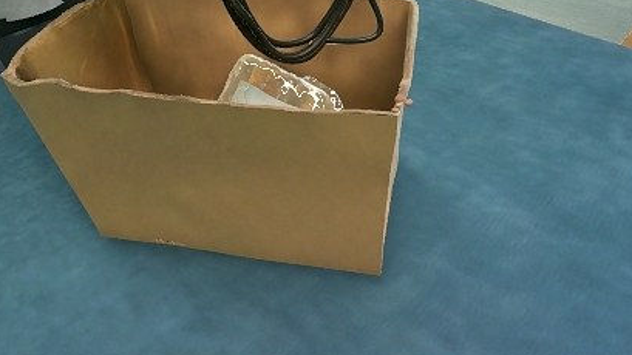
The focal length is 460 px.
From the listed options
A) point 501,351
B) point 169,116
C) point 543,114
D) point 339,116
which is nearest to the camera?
point 339,116

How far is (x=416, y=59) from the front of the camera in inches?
21.79

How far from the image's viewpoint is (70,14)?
323 mm

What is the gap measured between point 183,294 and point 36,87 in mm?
168

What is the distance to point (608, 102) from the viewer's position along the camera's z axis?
1.562 ft

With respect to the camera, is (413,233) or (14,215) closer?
(413,233)

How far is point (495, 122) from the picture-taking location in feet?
1.518

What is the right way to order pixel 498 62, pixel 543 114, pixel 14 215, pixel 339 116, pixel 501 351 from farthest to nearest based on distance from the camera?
pixel 498 62 → pixel 543 114 → pixel 14 215 → pixel 501 351 → pixel 339 116

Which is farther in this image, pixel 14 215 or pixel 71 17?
pixel 14 215

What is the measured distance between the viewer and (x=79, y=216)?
1.326 ft

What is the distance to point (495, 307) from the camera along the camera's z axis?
1.056 ft

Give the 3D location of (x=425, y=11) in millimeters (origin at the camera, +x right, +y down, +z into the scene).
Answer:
(155, -234, 640)

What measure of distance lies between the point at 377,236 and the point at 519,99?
0.919ft

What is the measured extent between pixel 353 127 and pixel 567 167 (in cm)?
27.2

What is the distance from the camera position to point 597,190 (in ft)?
1.285

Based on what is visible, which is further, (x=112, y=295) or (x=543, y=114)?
(x=543, y=114)

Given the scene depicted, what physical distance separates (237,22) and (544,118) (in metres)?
0.342

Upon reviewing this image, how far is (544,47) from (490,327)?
39.9 centimetres

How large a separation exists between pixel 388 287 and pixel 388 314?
2.1 centimetres

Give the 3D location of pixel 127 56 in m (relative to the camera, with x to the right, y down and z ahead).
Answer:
(-0.153, -0.099, 0.383)

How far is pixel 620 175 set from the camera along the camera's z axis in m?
0.403

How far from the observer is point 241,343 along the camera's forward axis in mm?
316

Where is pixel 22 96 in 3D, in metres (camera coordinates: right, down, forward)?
(-0.174, -0.048, 0.284)
